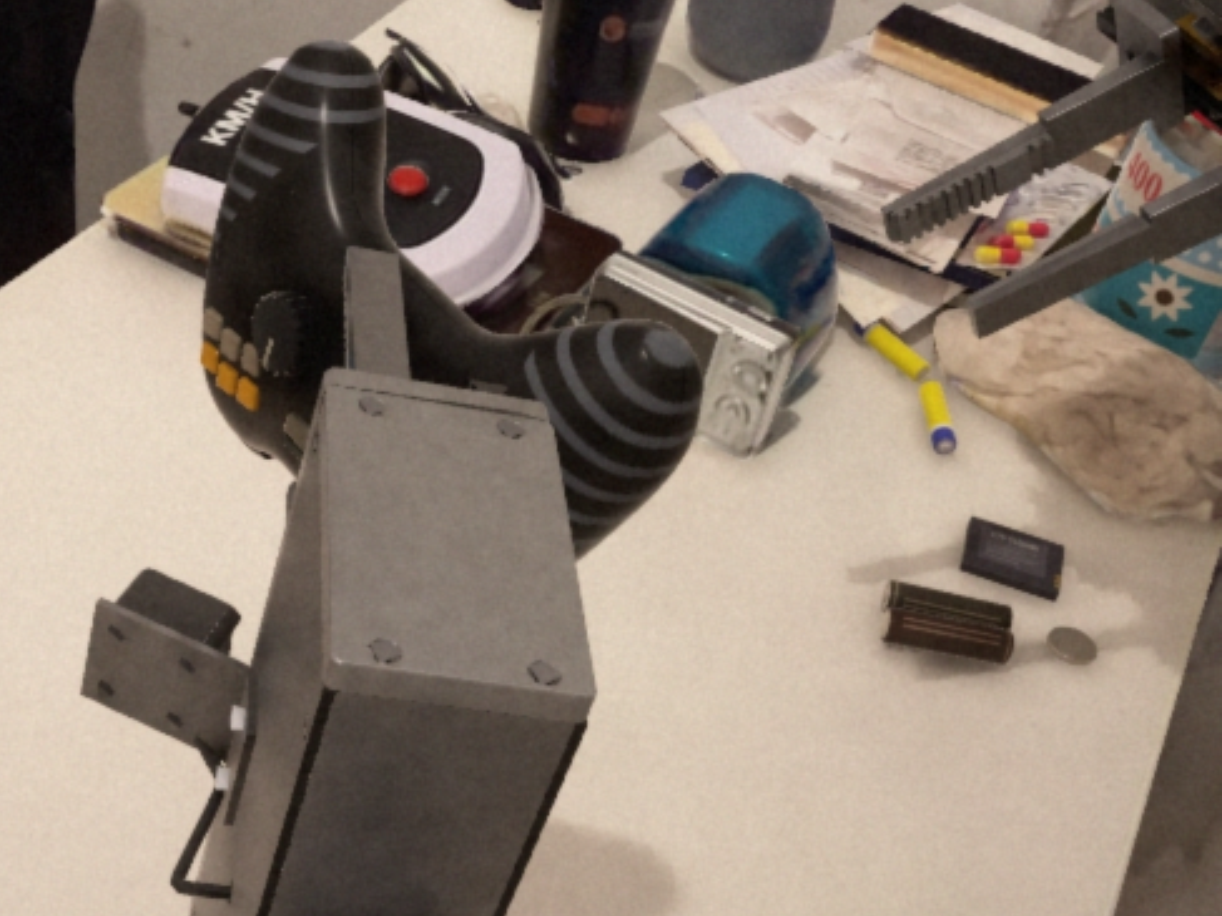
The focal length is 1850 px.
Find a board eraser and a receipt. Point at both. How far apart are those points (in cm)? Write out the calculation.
Board eraser: pixel (1037, 81), depth ≈ 93.6 cm
Receipt: pixel (892, 84), depth ≈ 94.5 cm
Difference across the image ≈ 7.1 cm
Depth difference = 94.5 - 93.6 = 0.9 cm
Straight-line distance = √(difference across the image² + depth difference²) = √(7.1² + 0.9²) = 7.2 cm
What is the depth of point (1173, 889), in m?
1.37
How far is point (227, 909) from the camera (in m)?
0.36
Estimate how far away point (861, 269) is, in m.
0.89
